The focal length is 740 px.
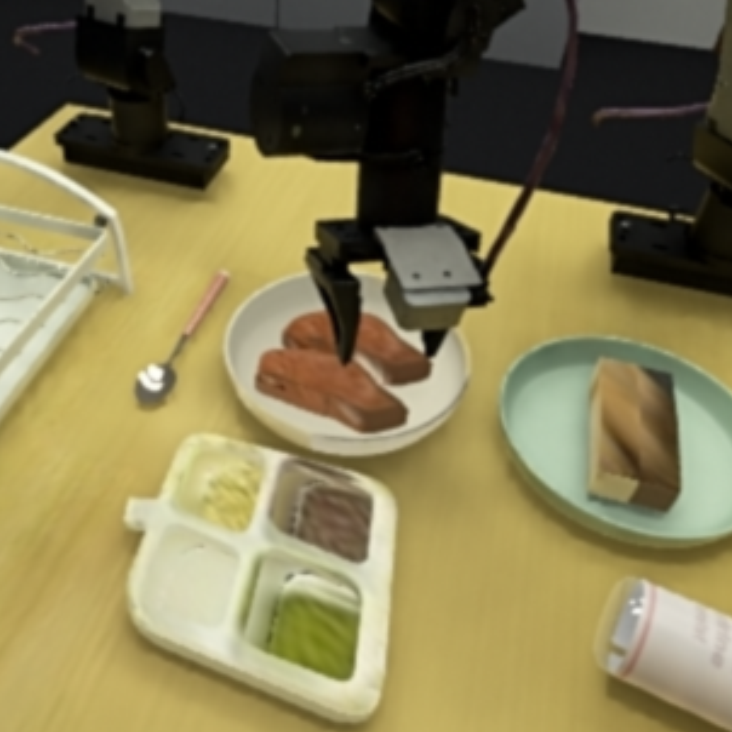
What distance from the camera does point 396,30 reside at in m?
0.468

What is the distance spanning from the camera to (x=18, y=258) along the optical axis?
702 millimetres

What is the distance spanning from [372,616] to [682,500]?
0.271 metres

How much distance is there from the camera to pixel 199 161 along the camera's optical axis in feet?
2.621

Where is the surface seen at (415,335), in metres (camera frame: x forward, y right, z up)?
(0.692, 0.043, 0.029)

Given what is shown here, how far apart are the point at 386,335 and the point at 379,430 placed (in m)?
0.097

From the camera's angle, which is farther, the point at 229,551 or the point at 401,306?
the point at 229,551

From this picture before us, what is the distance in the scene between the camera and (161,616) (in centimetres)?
45.1

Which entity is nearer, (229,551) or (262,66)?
(262,66)

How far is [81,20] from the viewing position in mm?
703

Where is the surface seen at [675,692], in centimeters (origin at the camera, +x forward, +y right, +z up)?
(46.0, 17.4, -18.6)

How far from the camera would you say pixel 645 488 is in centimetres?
56.8

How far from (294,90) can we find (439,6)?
0.301 ft

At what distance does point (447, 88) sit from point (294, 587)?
33.6cm

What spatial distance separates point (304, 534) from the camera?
1.701 ft

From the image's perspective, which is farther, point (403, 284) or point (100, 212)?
point (100, 212)

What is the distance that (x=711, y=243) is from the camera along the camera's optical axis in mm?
737
